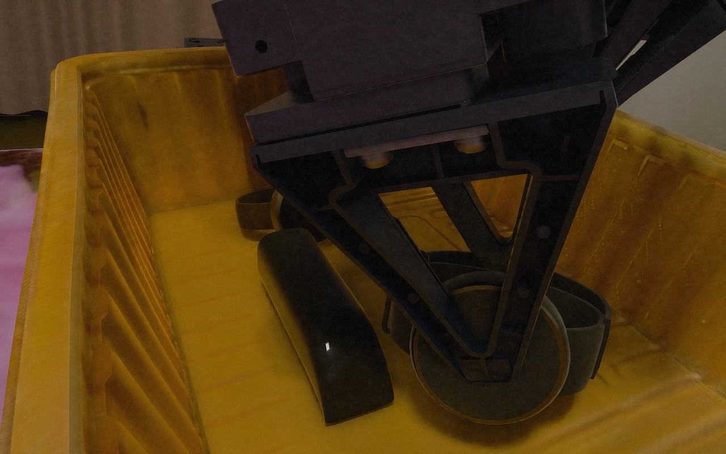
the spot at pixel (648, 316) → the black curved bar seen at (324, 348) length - 5 inches
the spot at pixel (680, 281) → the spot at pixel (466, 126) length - 5 inches
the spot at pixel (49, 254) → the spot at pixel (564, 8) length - 4 inches
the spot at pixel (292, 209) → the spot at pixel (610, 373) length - 5 inches
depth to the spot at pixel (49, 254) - 4 inches
